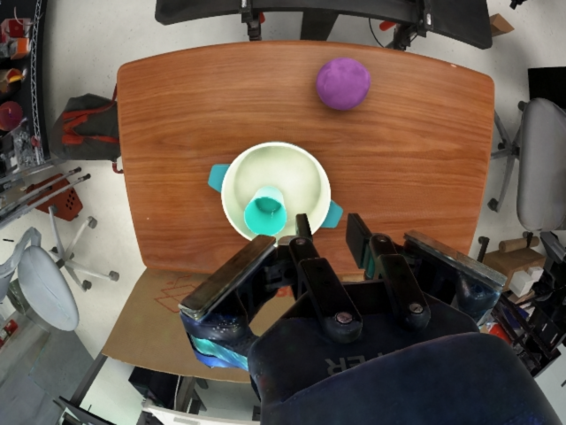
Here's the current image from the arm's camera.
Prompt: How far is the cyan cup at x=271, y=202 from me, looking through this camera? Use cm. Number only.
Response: 34.0

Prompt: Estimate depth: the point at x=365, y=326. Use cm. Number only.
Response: 7.3

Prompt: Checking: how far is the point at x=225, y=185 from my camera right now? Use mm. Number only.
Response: 280

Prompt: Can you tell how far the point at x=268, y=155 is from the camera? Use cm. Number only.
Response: 31.9

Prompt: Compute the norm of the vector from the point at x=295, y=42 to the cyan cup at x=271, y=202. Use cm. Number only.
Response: 21.8

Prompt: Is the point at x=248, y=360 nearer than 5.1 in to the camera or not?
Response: yes

